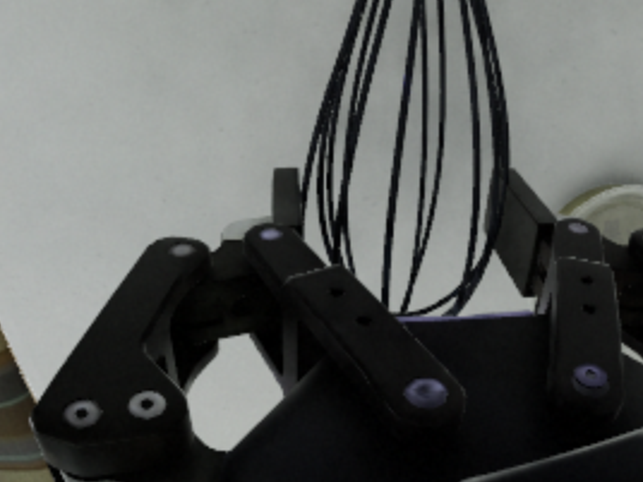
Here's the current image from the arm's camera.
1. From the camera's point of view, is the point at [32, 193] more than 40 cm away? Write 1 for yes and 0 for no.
0
